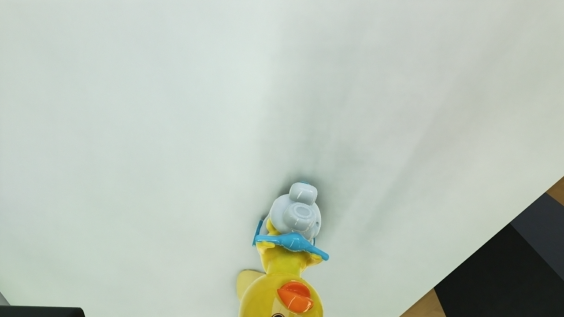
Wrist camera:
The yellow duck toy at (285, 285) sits 136 mm from the camera.
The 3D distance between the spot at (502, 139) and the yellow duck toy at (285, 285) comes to 174 mm.
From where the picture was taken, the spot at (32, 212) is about 272 mm away.
